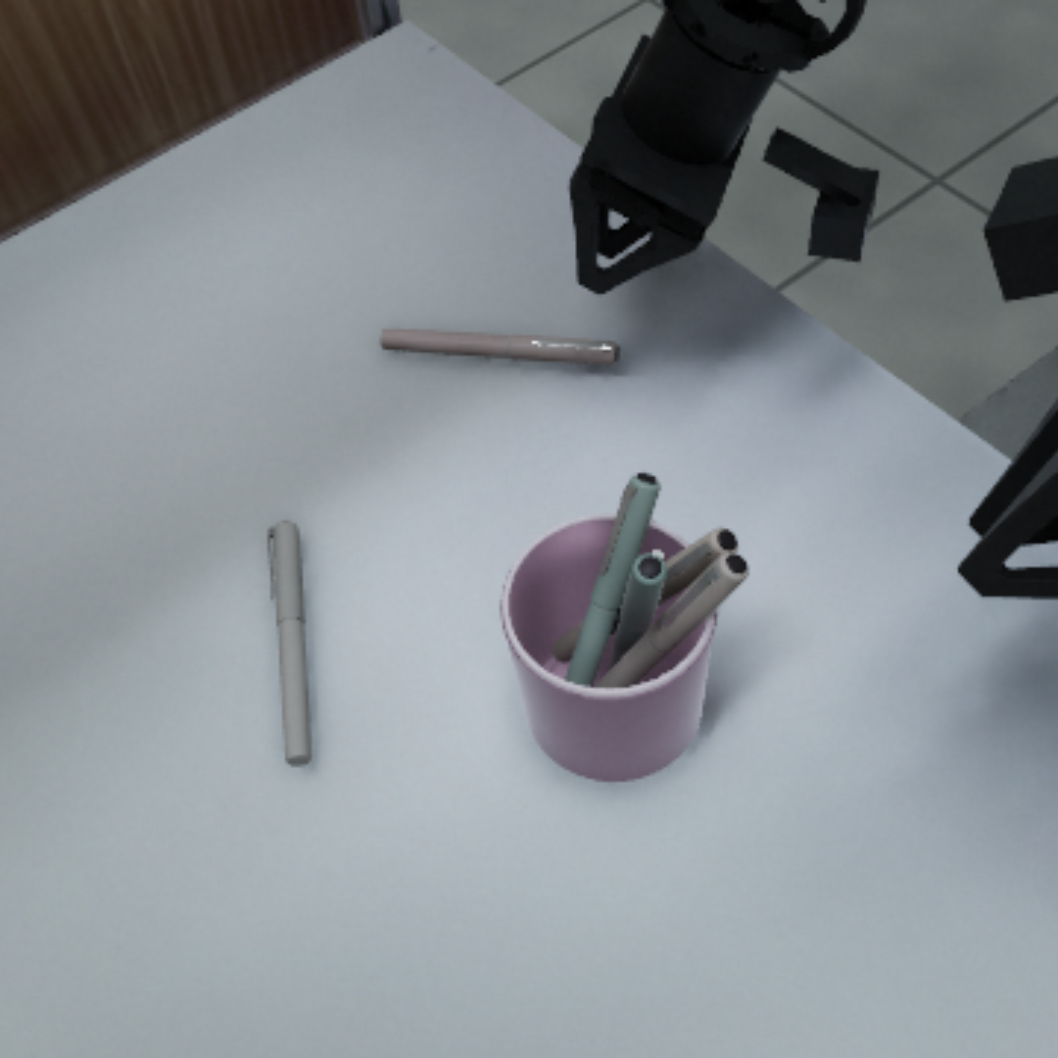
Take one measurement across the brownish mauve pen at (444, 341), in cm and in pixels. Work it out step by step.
Actual span ≈ 7.7 cm
Endpoints: (379, 337), (508, 346)
Span in the image = √((508 − 379)² + (346 − 337)²) = 129 px
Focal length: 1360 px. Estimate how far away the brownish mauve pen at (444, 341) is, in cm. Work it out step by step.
Distance = focal length × actual span / span in the image = 1360 × 7.7 / 129 = 81.2 cm
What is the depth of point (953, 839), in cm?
60.2
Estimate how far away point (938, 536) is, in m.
0.692
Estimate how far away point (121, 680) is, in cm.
69.2
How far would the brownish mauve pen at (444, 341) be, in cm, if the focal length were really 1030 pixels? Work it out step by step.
Distance = focal length × actual span / span in the image = 1030 × 7.7 / 129 = 61.5 cm
